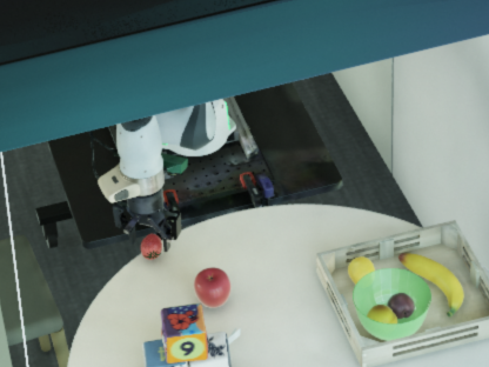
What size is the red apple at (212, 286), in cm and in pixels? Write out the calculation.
Physical size ≈ 8.2 cm
Edges: (212, 267), (212, 307)
Size in pixels = 307 - 267 = 40 px
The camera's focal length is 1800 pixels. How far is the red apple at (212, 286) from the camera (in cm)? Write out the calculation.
Distance from the camera = focal length · physical size / size in pixels = 1800 · 8.2 / 40 = 369.0 cm
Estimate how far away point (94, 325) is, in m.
3.650
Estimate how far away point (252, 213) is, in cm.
385.0
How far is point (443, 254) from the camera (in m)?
3.704
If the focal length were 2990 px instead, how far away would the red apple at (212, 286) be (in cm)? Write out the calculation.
Distance from the camera = focal length · physical size / size in pixels = 2990 · 8.2 / 40 = 612.9 cm
